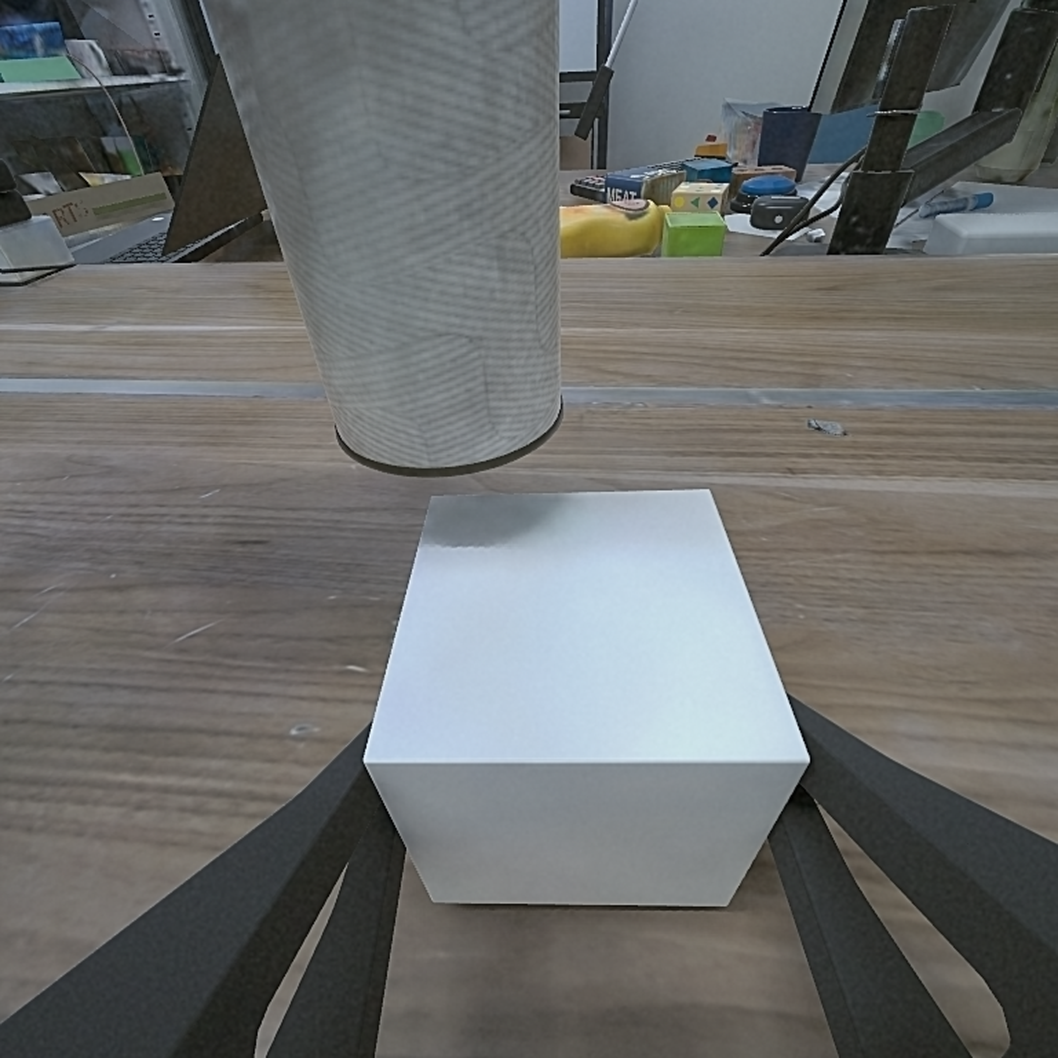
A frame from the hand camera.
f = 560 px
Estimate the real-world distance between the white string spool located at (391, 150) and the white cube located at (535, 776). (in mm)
87 millimeters
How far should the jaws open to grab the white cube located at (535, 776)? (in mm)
65 millimeters
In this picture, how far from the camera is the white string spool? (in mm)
69 millimeters
